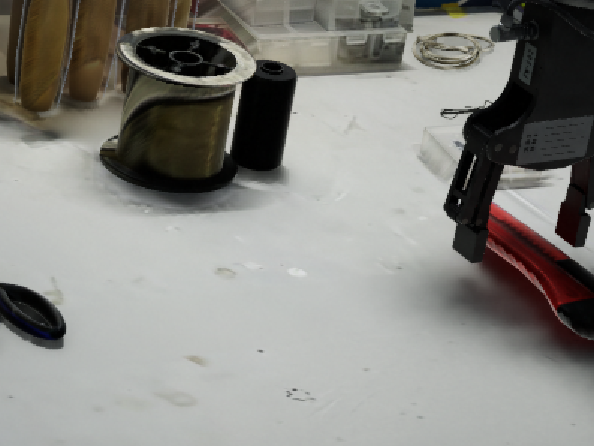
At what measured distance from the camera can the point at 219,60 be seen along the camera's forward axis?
1890 mm

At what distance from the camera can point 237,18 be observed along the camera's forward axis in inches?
80.11

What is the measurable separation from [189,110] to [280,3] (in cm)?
19.8

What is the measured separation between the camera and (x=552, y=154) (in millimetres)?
1804

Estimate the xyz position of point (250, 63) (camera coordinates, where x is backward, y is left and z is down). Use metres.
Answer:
(-1.872, 0.025, -0.086)

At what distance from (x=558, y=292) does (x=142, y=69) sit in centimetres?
25.4

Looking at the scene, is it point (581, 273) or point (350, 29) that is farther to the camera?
point (350, 29)

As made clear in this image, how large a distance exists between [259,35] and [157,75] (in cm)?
19.1

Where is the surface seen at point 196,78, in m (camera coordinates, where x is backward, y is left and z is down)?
(-1.842, 0.053, -0.077)

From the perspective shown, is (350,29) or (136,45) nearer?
(136,45)

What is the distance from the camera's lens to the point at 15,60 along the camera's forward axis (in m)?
1.945

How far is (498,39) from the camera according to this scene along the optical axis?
1.757 meters

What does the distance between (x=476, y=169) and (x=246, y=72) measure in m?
0.151

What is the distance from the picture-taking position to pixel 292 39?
2.020 metres

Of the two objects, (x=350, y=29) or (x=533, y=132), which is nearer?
(x=533, y=132)

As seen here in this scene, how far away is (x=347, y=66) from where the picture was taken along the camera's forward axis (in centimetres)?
205.0

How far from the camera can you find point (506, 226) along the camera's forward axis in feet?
6.042
